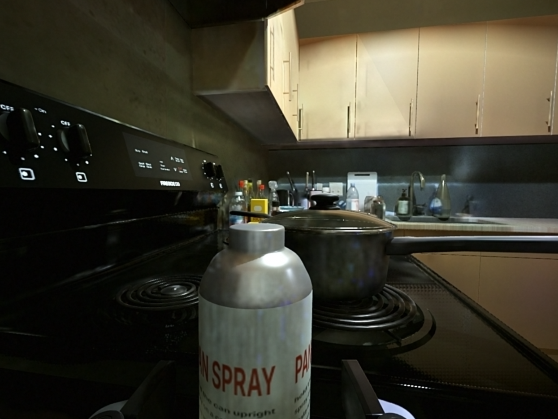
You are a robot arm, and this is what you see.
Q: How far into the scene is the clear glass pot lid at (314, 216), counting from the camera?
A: 335mm.
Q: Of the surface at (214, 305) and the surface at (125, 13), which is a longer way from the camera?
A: The surface at (125, 13).
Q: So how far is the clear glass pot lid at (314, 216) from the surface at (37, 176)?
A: 357mm.
